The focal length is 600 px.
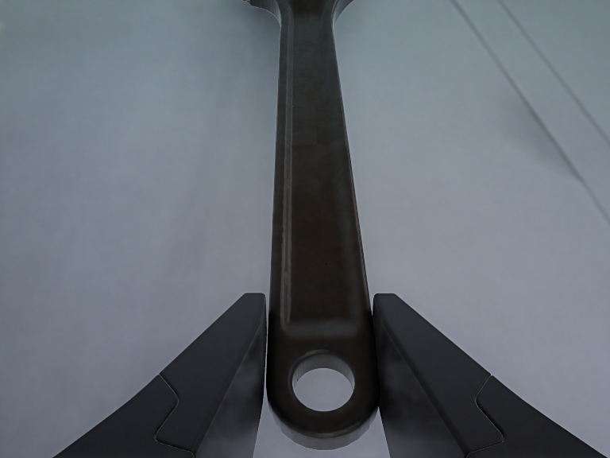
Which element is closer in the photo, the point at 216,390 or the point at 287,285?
the point at 216,390

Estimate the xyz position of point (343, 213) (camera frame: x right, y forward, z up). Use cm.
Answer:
(0.9, 13.6, 0.4)

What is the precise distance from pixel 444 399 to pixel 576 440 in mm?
16

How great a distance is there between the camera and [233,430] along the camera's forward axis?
0.087m

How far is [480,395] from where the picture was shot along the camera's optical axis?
79 millimetres

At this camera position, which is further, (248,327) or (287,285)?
(287,285)

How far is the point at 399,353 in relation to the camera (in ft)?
0.307

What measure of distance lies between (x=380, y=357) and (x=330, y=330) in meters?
0.013

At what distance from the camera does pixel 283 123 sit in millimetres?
156

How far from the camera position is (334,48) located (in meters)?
0.179

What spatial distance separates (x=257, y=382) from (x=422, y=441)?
32 millimetres

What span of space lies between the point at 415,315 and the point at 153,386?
0.047 metres

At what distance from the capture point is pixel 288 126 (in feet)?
0.512

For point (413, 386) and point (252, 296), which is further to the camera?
point (252, 296)

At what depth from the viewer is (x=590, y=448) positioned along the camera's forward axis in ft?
0.224

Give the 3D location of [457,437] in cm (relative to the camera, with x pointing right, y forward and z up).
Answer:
(1.8, 7.1, -2.5)

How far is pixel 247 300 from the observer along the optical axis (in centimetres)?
11.1

